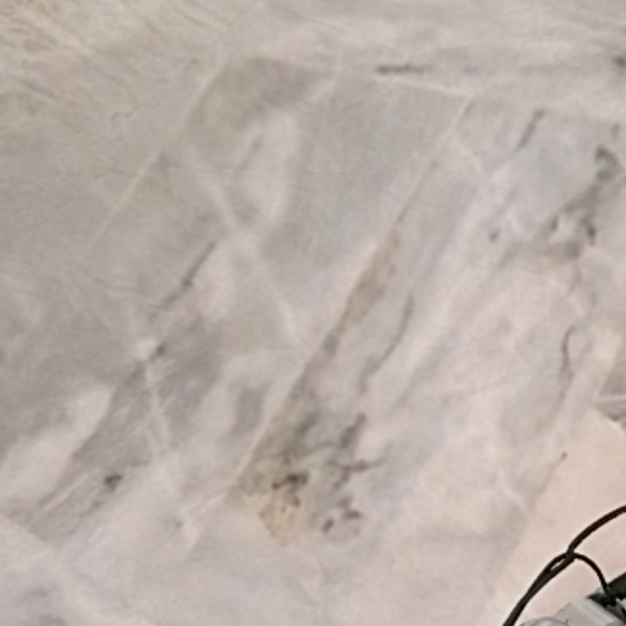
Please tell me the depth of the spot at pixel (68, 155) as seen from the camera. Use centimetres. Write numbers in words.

three hundred twenty-five centimetres

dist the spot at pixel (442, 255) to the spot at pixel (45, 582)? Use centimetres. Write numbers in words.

sixty-three centimetres

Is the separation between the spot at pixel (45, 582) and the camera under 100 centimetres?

no

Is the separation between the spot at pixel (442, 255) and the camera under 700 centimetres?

yes

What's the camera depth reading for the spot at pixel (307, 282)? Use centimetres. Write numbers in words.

three hundred five centimetres

